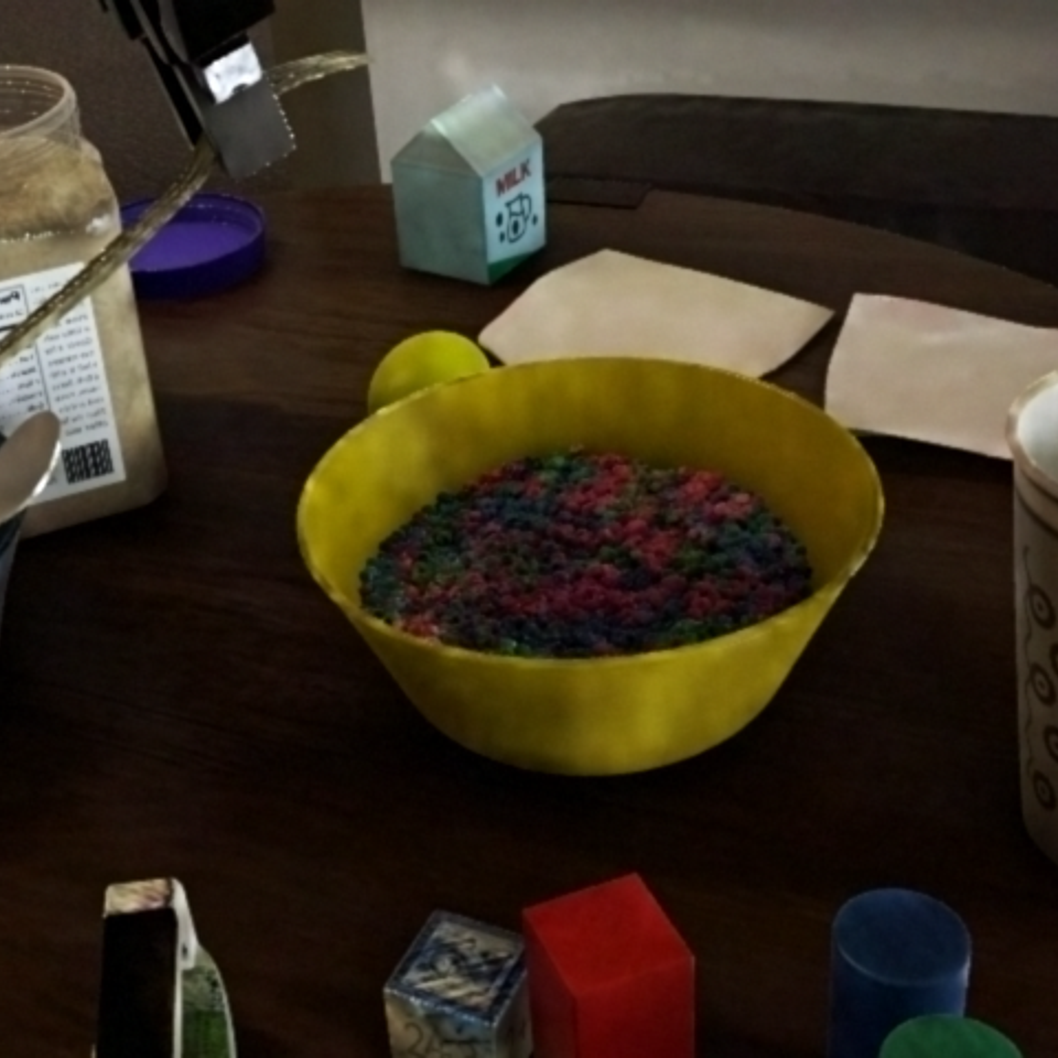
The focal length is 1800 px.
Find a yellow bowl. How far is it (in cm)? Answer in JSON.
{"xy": [653, 706], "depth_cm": 49.5}
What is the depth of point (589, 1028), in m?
0.396
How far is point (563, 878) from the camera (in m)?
0.501
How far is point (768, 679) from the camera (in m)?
0.515
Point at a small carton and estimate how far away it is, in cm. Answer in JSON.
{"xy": [474, 197], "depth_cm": 80.2}
